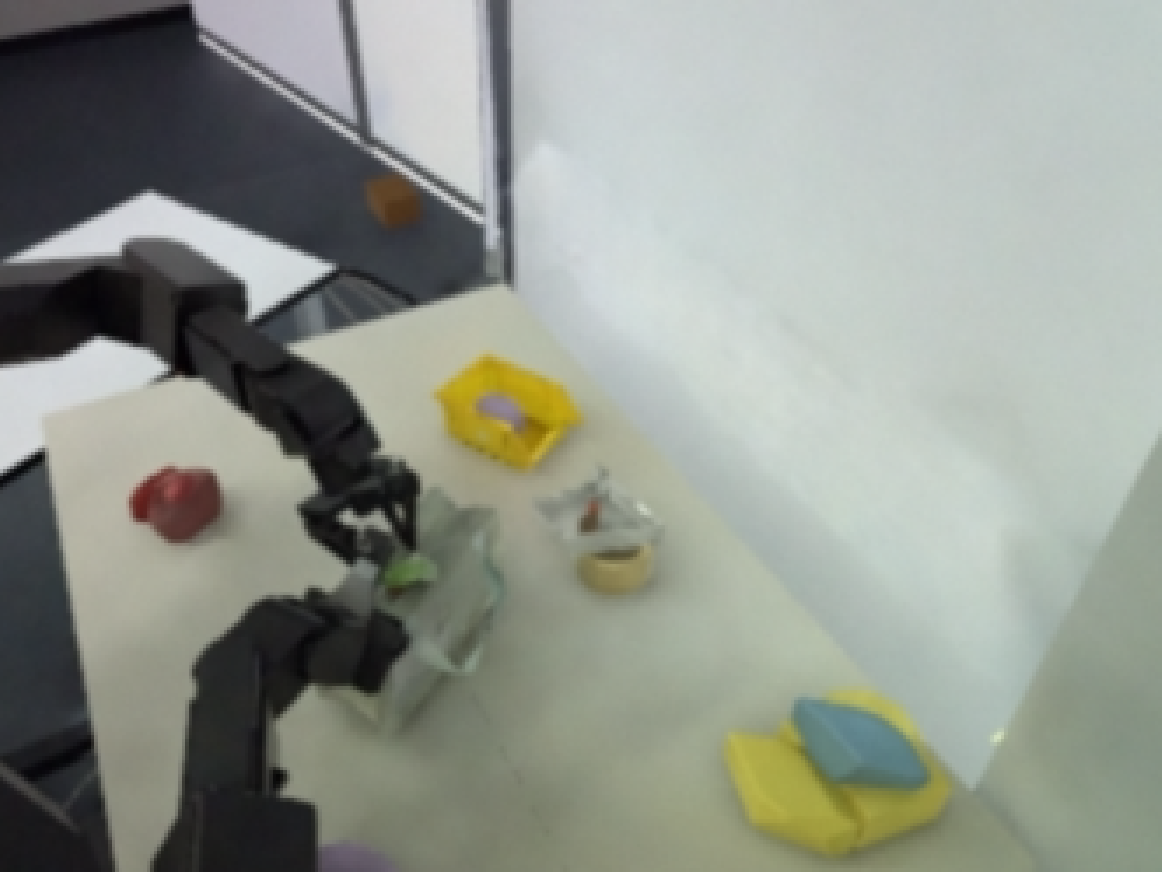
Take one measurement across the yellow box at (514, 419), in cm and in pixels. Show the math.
True size ≈ 17.7 cm
Edge pixels: (469, 366), (544, 455)
Size in pixels = √((544 − 469)² + (455 − 366)²) = 116 px
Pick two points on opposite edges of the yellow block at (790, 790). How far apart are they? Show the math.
True size ≈ 8.2 cm
Edge pixels: (769, 833), (807, 756)
Size in pixels = √((807 − 769)² + (833 − 756)²) = 86 px
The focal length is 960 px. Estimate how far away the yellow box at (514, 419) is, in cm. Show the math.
Depth = focal length × true size ÷ size in pixels = 960 × 17.7 ÷ 116 = 146.5 cm
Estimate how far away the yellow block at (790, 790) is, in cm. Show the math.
Depth = focal length × true size ÷ size in pixels = 960 × 8.2 ÷ 86 = 91.5 cm
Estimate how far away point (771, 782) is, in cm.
90.3
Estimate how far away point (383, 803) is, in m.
0.98
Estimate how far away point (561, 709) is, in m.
1.05
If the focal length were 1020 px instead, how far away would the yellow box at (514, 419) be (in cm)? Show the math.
Depth = focal length × true size ÷ size in pixels = 1020 × 17.7 ÷ 116 = 155.6 cm
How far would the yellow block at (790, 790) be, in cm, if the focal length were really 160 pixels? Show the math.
Depth = focal length × true size ÷ size in pixels = 160 × 8.2 ÷ 86 = 15.3 cm
